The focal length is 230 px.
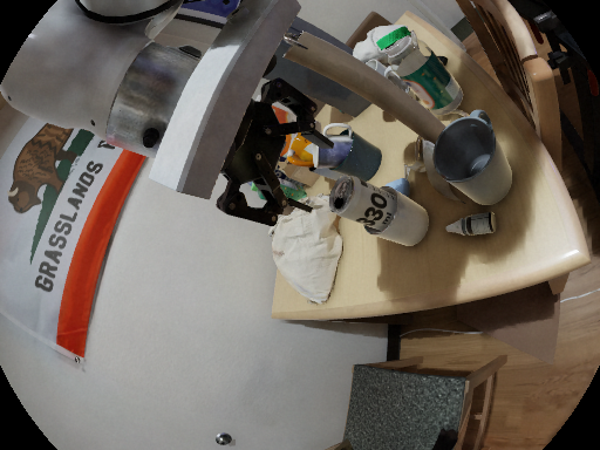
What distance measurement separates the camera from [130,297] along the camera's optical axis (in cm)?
61.1

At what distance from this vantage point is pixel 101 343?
492 millimetres

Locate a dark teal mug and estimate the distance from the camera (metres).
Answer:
(361, 164), 0.468 metres

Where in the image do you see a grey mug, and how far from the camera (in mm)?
(486,165), 171 mm

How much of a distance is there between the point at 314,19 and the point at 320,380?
80.03 inches

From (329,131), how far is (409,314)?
1.014 meters

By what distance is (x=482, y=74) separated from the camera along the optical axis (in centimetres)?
24.8

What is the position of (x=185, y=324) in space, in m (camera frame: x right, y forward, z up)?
(-0.398, 0.675, -0.345)

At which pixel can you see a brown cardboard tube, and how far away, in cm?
(368, 77), 23.9 cm

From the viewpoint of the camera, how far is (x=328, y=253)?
1.718 ft

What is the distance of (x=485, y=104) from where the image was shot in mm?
245

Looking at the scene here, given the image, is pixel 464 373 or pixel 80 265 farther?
pixel 464 373

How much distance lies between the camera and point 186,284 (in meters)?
0.729

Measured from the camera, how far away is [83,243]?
22.21 inches

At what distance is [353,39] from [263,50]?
1527 mm

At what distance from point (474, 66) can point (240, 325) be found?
99.6cm

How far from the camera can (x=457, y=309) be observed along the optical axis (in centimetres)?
83.2

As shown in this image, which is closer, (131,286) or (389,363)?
(131,286)

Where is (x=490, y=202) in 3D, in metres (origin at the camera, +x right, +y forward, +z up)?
(0.245, 0.221, 0.029)

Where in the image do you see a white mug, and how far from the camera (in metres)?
(406, 216), 0.297 metres

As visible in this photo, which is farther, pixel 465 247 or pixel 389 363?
pixel 389 363
